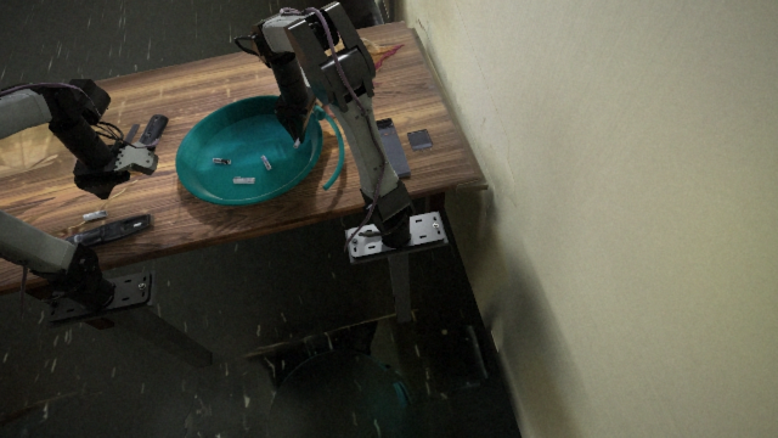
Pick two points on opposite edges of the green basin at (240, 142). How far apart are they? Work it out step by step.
Actual span ≈ 40.3 cm
Edges: (175, 165), (341, 134)
Apparent span = √((341 - 175)² + (165 - 134)²) = 169 px
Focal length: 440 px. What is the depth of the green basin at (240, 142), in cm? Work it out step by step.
Depth = focal length × actual span / apparent span = 440 × 40.3 / 169 = 104.9 cm
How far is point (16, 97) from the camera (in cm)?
68.3
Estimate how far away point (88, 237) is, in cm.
98.4
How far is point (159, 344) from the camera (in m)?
1.12
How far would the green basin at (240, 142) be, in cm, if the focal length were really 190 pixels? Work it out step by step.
Depth = focal length × actual span / apparent span = 190 × 40.3 / 169 = 45.3 cm
